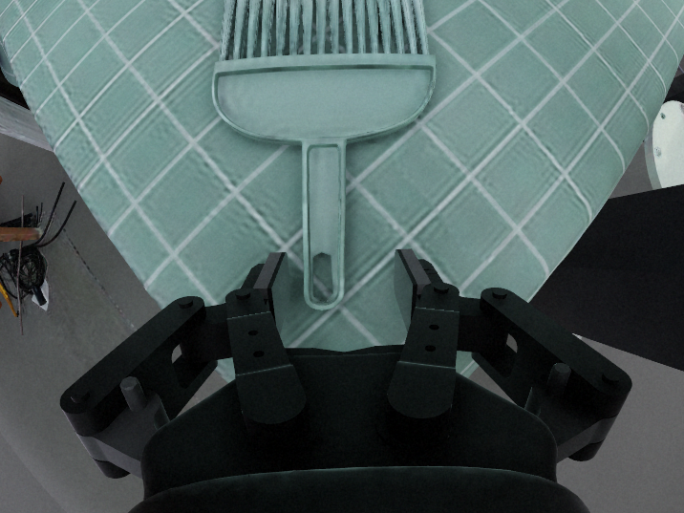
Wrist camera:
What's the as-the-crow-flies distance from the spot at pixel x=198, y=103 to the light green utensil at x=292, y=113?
About 5.6 centimetres
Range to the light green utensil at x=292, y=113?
About 17.4 centimetres
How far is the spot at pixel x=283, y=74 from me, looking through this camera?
About 17.3 centimetres
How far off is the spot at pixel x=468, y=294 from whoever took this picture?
About 18.2 centimetres
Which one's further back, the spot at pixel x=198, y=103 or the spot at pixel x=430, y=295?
The spot at pixel x=198, y=103
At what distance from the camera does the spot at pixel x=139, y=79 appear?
About 17.8 centimetres
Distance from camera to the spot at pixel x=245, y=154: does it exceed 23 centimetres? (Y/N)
N
